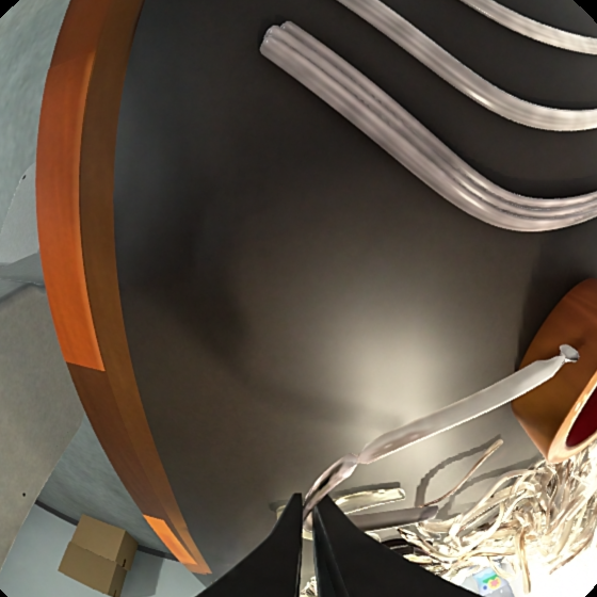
Prompt: The point at (x=483, y=551) from the translucent strip seen at (x=378, y=451), distance?
Response: ~317mm

Prompt: How far are the point at (x=303, y=48) and the point at (x=528, y=122) from each other?
Response: ~87mm

Prompt: Need the camera-distance difference: the point at (x=483, y=551) minus the translucent strip seen at (x=378, y=451).
Response: ~113mm

Prompt: Which of the point at (x=415, y=164) and the point at (x=23, y=317) is the camera farther from?
Response: the point at (x=23, y=317)

Prompt: Please report the distance between the lens and the point at (x=528, y=122).
Response: ~68mm

